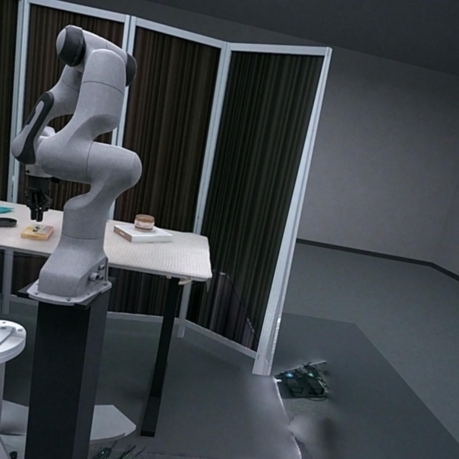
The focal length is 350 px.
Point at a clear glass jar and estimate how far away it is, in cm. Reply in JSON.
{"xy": [147, 222], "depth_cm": 155.1}
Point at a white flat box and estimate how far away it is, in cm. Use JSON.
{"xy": [128, 235], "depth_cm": 148.3}
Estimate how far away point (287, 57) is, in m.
1.767
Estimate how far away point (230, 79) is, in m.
1.921
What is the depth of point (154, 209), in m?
2.035
